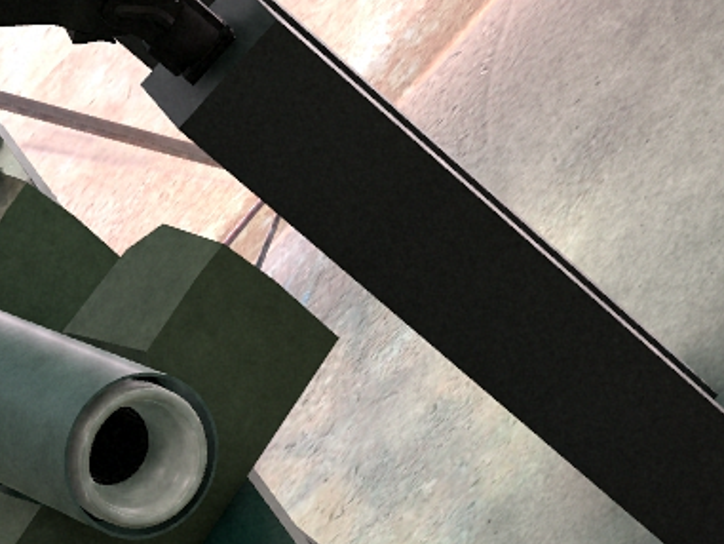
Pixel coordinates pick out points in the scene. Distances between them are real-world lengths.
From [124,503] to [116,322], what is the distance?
234 millimetres

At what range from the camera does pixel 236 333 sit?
11.200 feet

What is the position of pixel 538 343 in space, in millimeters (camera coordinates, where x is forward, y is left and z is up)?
(4138, -175, -70)

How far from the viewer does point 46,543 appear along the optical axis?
10.974 ft

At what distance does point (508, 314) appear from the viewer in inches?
162.07

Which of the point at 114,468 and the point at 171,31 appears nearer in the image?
the point at 114,468

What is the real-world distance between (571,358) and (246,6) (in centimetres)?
49.1

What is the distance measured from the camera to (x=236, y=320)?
3.412 metres

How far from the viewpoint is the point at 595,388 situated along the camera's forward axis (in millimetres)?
4176

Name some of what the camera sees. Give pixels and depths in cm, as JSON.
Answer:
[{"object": "large grey cylinder", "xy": [38, 383], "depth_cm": 328.3}]

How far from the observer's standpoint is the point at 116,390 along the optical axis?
322.2 centimetres

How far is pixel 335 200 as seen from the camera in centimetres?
401.6

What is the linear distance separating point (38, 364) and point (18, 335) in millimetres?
88

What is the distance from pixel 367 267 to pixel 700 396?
15.57 inches

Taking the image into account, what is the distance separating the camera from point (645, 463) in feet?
13.854

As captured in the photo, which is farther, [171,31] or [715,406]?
[715,406]

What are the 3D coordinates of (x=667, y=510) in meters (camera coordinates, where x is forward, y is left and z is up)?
(4.250, -0.311, -0.242)

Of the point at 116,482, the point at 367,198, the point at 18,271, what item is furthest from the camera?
the point at 367,198
